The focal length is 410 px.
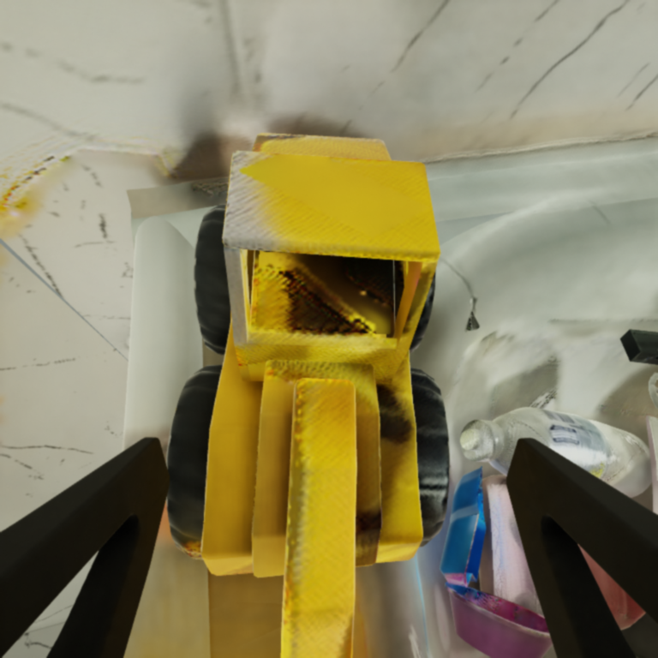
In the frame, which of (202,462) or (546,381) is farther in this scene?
(546,381)

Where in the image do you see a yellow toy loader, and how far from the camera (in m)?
(335, 248), 0.075 m

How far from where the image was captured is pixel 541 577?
3.06 inches

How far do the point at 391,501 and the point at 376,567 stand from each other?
84 millimetres

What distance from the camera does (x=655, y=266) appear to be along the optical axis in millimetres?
273

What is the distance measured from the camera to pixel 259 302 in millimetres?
95

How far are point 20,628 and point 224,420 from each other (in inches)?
2.02

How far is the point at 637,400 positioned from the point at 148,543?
429 millimetres

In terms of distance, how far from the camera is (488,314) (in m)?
0.254

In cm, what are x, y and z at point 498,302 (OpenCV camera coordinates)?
(10.3, -1.6, 25.1)

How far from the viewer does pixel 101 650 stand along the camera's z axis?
2.64 inches

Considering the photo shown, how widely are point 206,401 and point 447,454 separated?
7.2 cm

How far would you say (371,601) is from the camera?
0.504ft

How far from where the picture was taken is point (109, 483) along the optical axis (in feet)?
0.222

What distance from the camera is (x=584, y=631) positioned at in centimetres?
6.8

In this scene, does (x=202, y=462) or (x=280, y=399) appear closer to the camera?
(x=280, y=399)

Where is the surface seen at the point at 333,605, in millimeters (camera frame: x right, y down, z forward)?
(1, 47, 69)

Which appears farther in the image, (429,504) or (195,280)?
(195,280)
